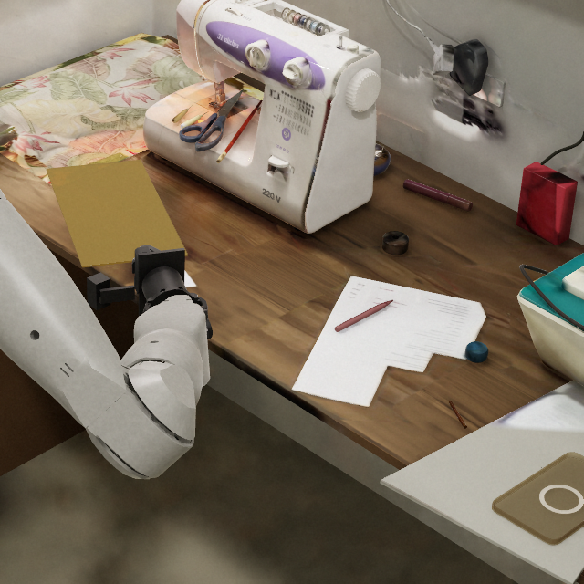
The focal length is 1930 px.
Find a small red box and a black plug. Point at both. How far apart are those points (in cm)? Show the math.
Small red box: at (537, 188), depth ≈ 291.5 cm
Black plug: at (473, 67), depth ≈ 295.1 cm
Difference in the image plane ≈ 20.9 cm
Depth difference = 295.1 - 291.5 = 3.6 cm
Distance = sqrt(difference in the image plane^2 + depth difference^2) = sqrt(20.9^2 + 3.6^2) = 21.2 cm
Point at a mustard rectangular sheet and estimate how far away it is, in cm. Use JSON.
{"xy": [124, 214], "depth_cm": 284.5}
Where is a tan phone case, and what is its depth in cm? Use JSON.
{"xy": [550, 514], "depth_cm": 240.3}
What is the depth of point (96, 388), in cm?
210.1
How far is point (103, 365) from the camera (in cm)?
210.2
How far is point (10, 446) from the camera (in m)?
3.57
